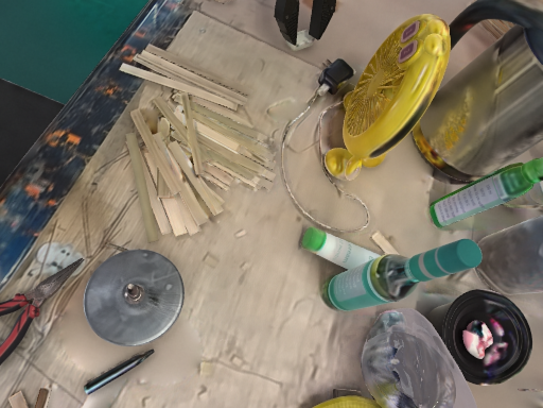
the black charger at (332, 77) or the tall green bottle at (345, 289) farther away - the black charger
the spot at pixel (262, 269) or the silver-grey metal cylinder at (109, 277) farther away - the spot at pixel (262, 269)
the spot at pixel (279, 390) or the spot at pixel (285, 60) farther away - the spot at pixel (285, 60)
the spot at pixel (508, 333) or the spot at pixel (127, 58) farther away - the spot at pixel (127, 58)
